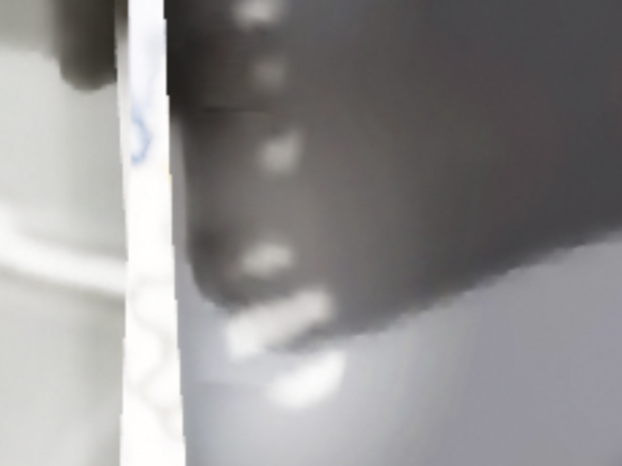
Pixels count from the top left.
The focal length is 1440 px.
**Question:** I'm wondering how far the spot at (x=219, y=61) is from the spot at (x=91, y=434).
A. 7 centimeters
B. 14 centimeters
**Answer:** A

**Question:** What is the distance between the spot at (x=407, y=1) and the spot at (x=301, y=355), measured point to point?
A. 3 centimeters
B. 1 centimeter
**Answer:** A

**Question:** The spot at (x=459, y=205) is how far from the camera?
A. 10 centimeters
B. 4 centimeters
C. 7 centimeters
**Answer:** A

